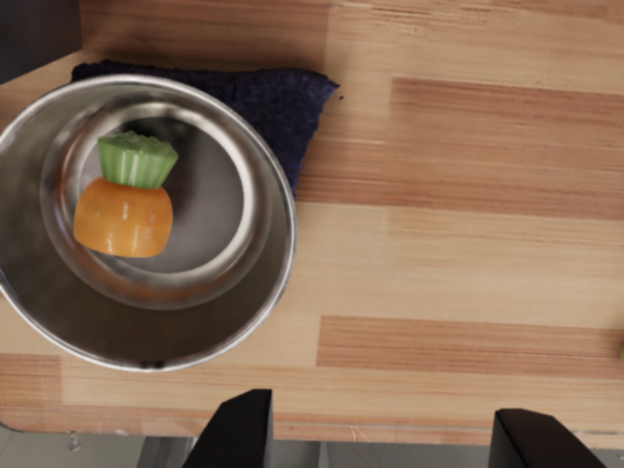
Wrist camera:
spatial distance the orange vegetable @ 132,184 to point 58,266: 0.055 m.
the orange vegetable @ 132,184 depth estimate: 0.244 m.
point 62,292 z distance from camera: 0.263 m.
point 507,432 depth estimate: 0.138 m.
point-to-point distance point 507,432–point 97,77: 0.167 m.
